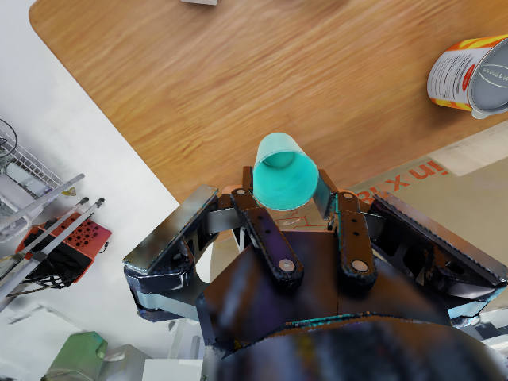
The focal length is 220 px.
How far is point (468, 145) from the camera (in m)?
0.291
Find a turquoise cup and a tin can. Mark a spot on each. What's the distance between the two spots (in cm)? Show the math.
Turquoise cup: at (286, 167), depth ~ 21.8 cm
Tin can: at (467, 54), depth ~ 20.1 cm
Offset across the image ~ 19.5 cm
Depth offset = 21.8 - 20.1 = 1.7 cm
Total distance = sqrt(offset across the image**2 + depth offset**2) = sqrt(19.5**2 + 1.7**2) = 19.6 cm
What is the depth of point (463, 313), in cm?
8.3
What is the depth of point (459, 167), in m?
0.278
